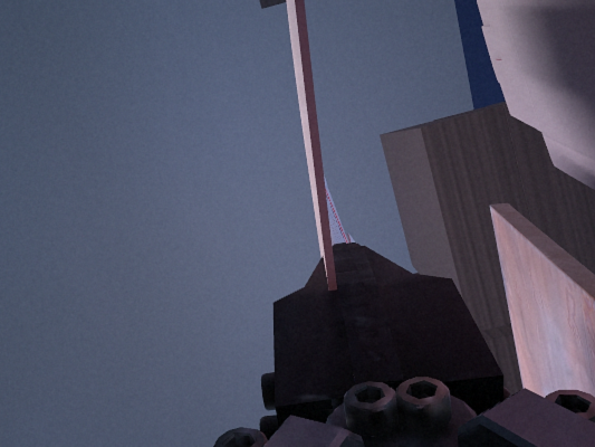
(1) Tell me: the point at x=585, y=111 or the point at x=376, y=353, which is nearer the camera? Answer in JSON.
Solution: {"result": "point at x=376, y=353"}
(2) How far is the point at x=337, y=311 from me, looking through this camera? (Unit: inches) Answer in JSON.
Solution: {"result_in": 3.7}
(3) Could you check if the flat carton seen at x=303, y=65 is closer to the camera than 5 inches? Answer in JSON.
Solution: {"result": true}
